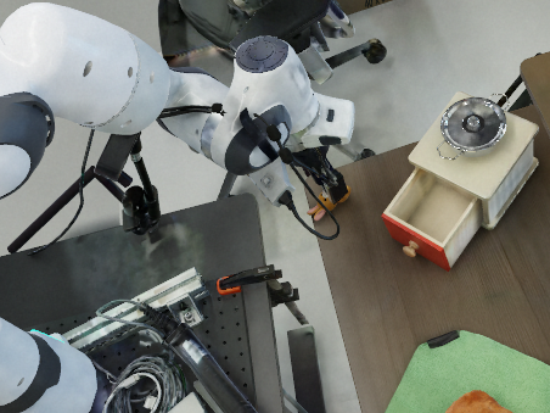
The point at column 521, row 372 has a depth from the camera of 1.11 m.
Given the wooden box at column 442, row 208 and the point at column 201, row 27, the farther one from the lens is the point at column 201, row 27.
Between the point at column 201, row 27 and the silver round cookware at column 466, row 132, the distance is 1.00 m.
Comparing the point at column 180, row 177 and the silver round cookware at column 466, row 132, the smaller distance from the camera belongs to the silver round cookware at column 466, row 132.
